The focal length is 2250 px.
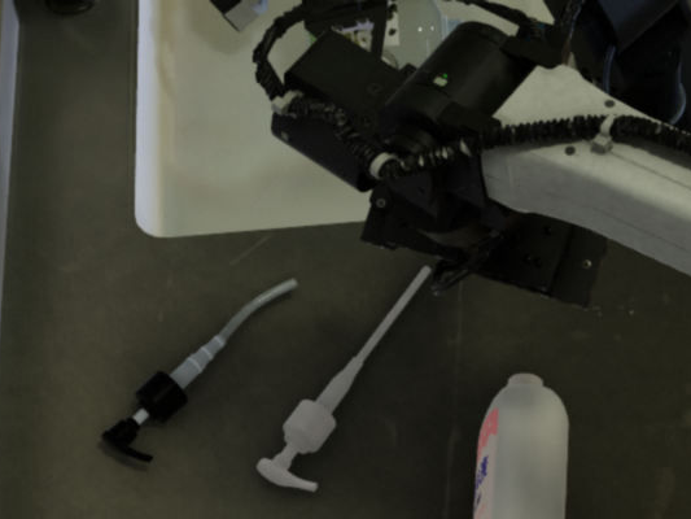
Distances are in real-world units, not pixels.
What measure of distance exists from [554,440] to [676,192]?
0.386 metres

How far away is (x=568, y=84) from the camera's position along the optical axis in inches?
42.83

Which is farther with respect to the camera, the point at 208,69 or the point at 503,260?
the point at 208,69

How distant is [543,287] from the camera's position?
1253 millimetres

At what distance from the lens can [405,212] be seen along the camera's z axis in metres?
1.172

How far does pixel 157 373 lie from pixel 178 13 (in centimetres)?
46.0

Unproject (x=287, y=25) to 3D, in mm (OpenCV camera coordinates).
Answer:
(-31, -125, 1201)

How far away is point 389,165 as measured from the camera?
1094 mm

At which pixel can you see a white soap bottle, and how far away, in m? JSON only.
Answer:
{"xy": [506, 459], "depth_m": 1.386}

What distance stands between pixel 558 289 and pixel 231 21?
2.038 ft

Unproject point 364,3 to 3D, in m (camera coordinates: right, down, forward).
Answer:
(0.015, -0.200, 1.758)

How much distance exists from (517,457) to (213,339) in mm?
262

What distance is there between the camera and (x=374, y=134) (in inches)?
45.47

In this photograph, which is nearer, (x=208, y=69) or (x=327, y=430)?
(x=327, y=430)

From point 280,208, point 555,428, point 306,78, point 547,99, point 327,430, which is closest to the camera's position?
point 547,99

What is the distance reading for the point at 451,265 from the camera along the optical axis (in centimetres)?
124.0

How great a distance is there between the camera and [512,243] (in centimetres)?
125.3

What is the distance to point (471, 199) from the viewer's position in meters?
1.121
